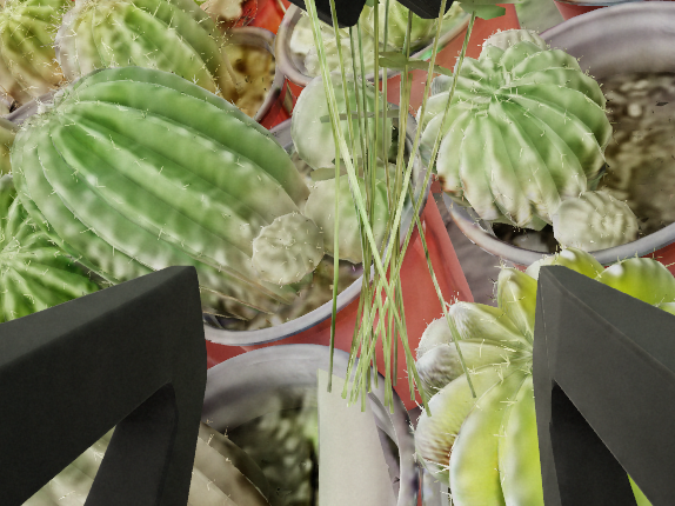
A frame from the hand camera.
how far forward must the claw go to be level with the surface at (x=278, y=357)
18.4 centimetres
Fingertips to the surface at (x=545, y=97), what's the distance?
20.3 centimetres
how far is the surface at (x=246, y=97) away from the gripper tips
38.8 centimetres
Gripper-frame vertical error to the surface at (x=278, y=357)?
13.2 centimetres down
